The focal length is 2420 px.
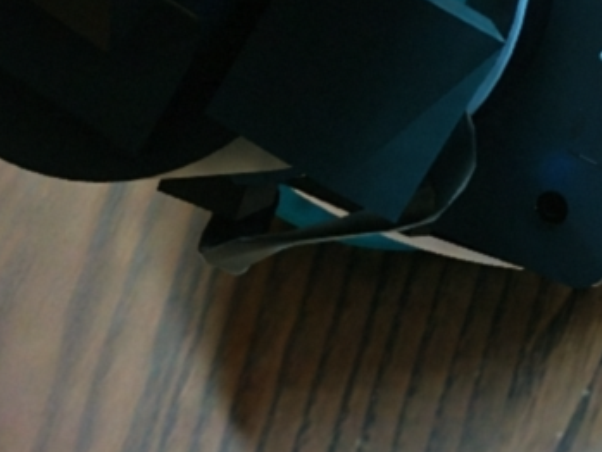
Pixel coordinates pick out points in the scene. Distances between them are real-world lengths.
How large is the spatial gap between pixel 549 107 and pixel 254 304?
18.4 centimetres

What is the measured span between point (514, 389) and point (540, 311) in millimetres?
21

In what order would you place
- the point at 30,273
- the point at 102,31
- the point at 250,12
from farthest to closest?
the point at 30,273
the point at 250,12
the point at 102,31

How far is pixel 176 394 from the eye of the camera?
0.512m

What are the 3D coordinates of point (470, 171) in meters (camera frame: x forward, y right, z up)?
(0.264, 0.019, 0.006)

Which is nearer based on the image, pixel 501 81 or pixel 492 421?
pixel 501 81

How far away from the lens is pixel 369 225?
0.285 metres

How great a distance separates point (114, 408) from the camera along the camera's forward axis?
20.14 inches

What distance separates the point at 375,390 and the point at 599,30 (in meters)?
0.173

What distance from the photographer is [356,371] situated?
0.510 metres

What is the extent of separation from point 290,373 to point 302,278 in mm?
25

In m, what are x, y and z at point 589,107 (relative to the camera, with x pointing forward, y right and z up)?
(0.348, 0.042, 0.017)

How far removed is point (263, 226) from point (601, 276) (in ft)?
0.163

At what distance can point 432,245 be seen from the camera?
16.46 inches

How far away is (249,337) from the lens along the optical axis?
1.703 feet

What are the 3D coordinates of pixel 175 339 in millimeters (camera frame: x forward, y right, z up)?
(521, -27, -24)

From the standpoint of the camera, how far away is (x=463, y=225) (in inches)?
13.95

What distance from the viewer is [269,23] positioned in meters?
0.247

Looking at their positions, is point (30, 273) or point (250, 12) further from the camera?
point (30, 273)

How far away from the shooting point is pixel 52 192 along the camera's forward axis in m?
0.552

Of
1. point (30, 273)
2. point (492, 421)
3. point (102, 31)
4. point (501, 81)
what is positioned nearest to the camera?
point (102, 31)

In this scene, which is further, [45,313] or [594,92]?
[45,313]

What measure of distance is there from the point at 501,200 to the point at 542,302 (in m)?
0.166
